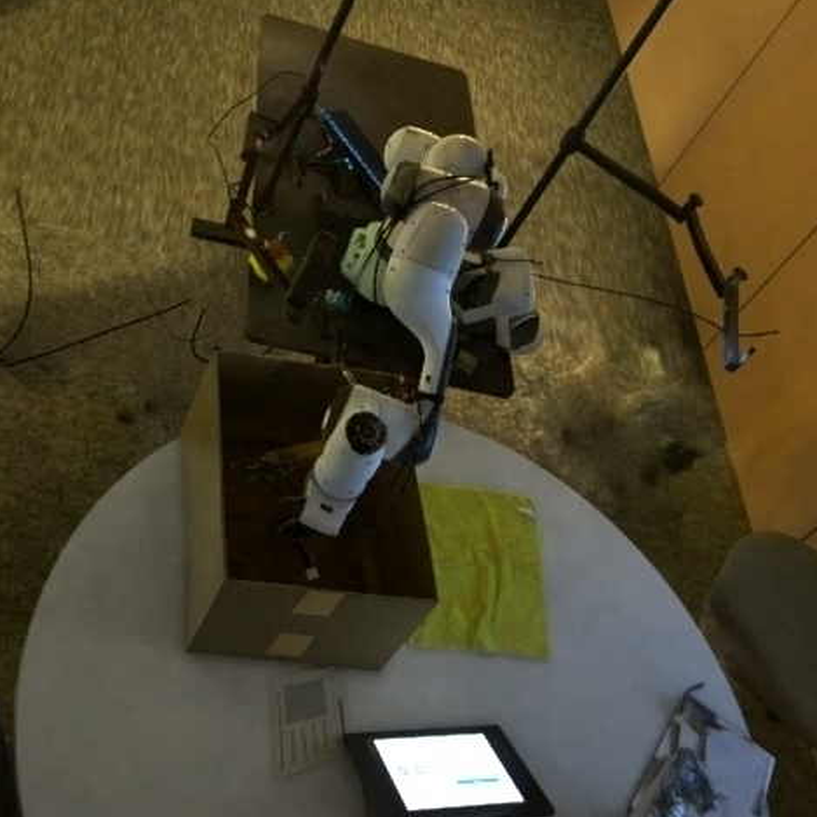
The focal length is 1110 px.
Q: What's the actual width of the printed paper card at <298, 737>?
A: 13 cm
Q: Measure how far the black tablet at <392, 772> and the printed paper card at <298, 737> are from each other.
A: 16 cm
